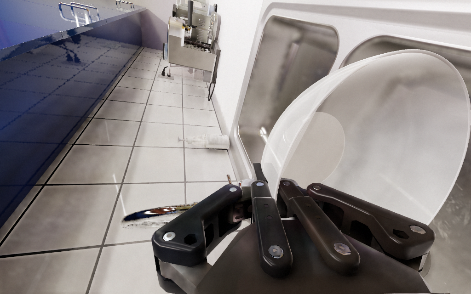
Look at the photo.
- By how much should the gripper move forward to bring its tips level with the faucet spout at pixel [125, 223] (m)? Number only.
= 0.107
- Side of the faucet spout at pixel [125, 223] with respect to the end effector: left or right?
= left
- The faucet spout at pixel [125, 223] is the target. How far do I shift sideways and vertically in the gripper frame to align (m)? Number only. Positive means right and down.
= [-0.201, 0.138]
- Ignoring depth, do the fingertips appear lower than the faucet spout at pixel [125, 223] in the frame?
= no
